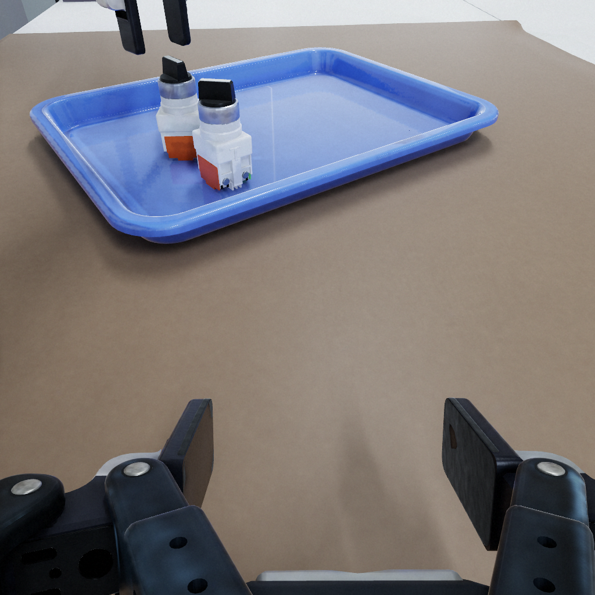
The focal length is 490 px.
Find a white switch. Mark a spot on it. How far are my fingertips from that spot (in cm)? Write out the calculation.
Where the fingertips would meet: at (327, 422), depth ≈ 14.7 cm
White switch: at (228, 150), depth ≈ 33.1 cm
Ahead = object depth - fingertip depth = 33.1 - 14.7 = 18.4 cm
Right of the fingertips ≈ -5.6 cm
Down from the fingertips ≈ -13.8 cm
Straight-line distance = sqrt(ahead^2 + right^2 + down^2) = sqrt(18.4^2 + (-5.6)^2 + (-13.8)^2) = 23.7 cm
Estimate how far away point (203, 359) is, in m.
0.235
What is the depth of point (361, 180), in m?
0.372
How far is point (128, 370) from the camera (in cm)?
23.0
